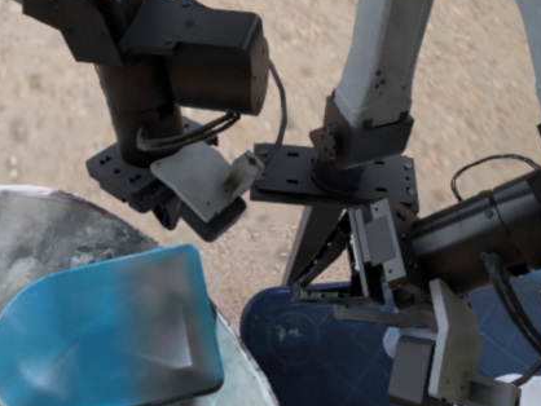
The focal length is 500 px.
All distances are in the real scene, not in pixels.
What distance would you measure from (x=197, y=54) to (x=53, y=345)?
1.001 feet

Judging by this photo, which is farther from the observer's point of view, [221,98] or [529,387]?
[529,387]

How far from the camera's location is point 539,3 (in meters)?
0.243

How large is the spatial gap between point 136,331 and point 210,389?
0.290 ft

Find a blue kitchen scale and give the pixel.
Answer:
(157, 349)

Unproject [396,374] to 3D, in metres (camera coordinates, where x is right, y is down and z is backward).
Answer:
(0.074, 0.100, -0.297)

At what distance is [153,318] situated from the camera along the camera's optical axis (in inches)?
18.89

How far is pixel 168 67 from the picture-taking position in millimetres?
348

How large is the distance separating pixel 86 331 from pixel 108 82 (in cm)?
24.2

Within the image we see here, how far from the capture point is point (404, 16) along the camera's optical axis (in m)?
0.388

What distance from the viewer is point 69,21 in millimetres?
297

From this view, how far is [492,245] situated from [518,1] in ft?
0.444

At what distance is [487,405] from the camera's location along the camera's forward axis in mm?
297

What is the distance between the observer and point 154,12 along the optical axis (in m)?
0.338

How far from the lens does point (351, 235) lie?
0.336 meters

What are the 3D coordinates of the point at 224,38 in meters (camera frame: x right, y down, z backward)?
(-0.030, -0.108, -0.320)
